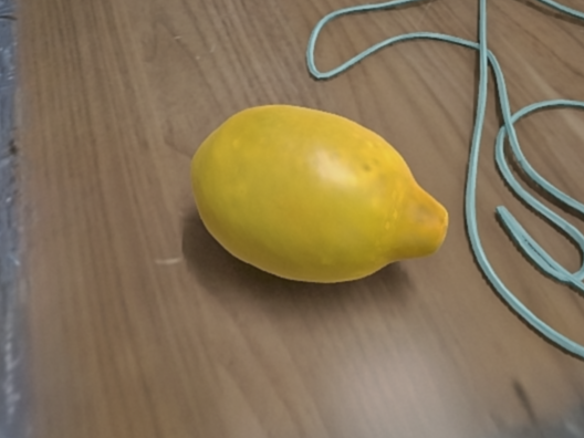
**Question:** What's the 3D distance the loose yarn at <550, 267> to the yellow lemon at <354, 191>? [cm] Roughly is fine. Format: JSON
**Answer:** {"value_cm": 9}

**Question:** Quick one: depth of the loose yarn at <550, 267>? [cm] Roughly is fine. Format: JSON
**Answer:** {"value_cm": 19}

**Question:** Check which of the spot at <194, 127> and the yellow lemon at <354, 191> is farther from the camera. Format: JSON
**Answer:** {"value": "spot at <194, 127>"}

